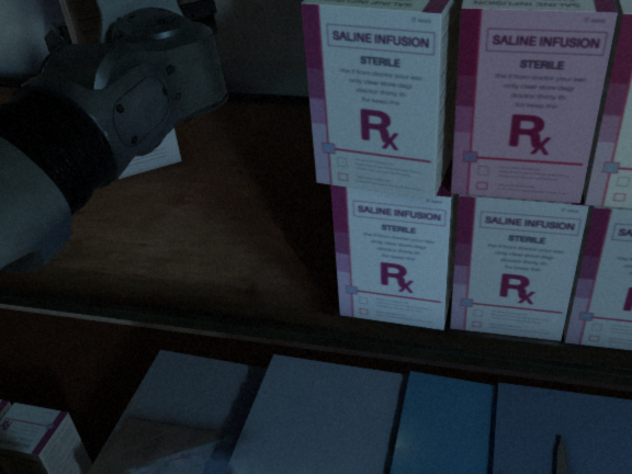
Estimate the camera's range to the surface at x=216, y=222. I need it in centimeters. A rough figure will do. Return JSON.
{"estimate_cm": 59}
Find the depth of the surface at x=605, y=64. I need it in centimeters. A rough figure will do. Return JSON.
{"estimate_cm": 34}
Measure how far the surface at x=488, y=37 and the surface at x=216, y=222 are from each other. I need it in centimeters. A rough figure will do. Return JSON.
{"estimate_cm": 32}
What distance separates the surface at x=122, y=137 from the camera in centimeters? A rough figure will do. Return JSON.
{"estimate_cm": 33}
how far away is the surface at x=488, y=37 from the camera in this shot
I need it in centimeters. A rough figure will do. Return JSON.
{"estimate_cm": 34}
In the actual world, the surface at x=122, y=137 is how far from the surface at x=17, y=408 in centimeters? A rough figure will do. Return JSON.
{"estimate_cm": 64}
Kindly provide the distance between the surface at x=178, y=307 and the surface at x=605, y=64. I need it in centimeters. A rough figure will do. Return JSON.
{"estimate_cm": 33}
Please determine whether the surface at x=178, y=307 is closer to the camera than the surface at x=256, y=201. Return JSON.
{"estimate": true}
